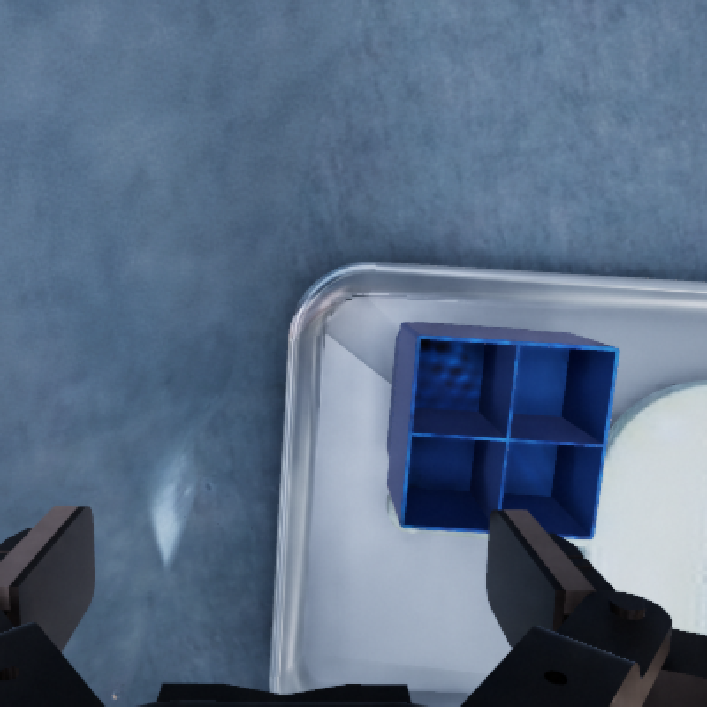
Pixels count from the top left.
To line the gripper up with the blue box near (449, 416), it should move 5.5 cm to the right and 0.6 cm up.
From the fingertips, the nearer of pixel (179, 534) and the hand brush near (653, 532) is pixel (179, 534).
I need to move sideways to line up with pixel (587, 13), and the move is 11.0 cm to the right.
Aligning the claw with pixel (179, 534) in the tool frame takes 5.0 cm to the left and 5.5 cm down.
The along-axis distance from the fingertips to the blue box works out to 8.7 cm.
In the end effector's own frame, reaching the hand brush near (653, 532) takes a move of 14.4 cm to the right, 5.0 cm down and 11.2 cm forward.
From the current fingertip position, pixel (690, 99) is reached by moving 15.1 cm to the right, 12.1 cm up and 12.3 cm forward.
